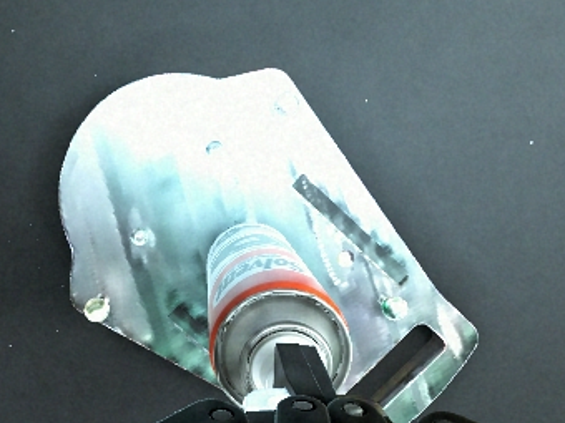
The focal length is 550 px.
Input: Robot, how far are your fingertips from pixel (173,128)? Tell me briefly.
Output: Distance is 191 mm.
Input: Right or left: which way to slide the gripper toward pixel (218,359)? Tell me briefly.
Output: Pixel (218,359)? left.
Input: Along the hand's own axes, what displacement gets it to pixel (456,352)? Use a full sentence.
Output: Shift 133 mm to the right, 68 mm down and 169 mm forward.
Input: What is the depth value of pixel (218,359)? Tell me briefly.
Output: I'd say 200 mm.
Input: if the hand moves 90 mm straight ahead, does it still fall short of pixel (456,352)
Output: yes
